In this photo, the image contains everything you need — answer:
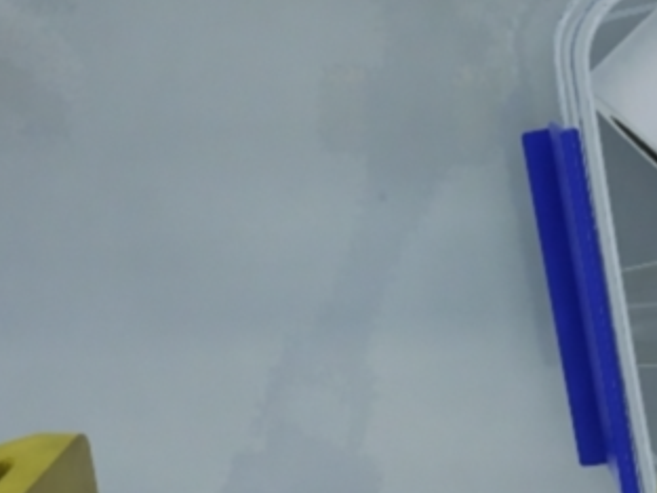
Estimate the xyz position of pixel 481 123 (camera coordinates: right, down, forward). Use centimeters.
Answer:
(5.4, -4.5, 31.0)

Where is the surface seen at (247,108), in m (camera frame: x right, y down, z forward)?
(-0.030, -0.052, 0.316)

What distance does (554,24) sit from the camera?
298 millimetres

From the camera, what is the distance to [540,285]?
1.062 ft

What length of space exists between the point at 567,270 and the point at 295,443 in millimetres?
133

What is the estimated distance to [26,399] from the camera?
357 millimetres

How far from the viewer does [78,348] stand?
0.348 meters

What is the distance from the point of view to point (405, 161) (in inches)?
12.44

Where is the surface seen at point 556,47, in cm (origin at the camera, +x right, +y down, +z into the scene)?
(6.4, -5.7, 24.3)

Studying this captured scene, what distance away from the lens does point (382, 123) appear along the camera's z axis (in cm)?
31.3

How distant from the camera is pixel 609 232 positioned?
244 millimetres

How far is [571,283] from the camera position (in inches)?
10.97

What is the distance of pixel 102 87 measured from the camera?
1.047 ft
